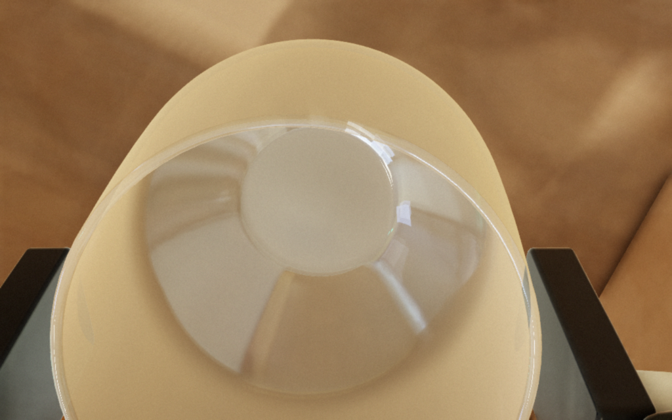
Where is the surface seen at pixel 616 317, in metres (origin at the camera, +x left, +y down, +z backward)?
(-0.081, 0.031, -0.205)

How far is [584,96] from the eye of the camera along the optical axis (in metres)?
0.208

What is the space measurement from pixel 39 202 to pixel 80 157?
0.062 ft

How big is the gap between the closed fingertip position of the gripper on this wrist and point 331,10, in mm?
99

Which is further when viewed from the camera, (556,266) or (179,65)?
(179,65)

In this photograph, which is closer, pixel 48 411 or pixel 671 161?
pixel 48 411

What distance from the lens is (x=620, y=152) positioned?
211 millimetres

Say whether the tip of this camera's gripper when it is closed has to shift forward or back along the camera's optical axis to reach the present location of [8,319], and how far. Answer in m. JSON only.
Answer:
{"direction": "back", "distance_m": 0.031}

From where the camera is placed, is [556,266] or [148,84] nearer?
[556,266]

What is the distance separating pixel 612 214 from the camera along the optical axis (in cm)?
21.5

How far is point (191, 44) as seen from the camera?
0.204 metres

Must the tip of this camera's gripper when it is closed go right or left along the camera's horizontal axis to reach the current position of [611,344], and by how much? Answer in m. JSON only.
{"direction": "right", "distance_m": 0.042}

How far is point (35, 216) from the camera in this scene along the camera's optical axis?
21.3 cm

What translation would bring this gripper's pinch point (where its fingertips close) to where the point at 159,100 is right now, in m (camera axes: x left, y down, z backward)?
(0.046, -0.042, -0.077)

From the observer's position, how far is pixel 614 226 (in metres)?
0.215

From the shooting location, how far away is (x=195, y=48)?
204 millimetres

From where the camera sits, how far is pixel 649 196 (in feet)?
0.701

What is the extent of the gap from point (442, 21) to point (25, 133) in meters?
0.126

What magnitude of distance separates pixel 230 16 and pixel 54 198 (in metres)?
0.075

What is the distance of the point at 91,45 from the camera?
0.203 metres

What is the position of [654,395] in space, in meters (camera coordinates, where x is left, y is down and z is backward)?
(-0.040, 0.023, -0.090)

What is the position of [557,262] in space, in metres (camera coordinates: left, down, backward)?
(-0.035, 0.008, -0.111)

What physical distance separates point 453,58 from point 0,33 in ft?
0.427

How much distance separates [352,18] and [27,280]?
0.127 metres

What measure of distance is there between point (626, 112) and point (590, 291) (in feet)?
0.401
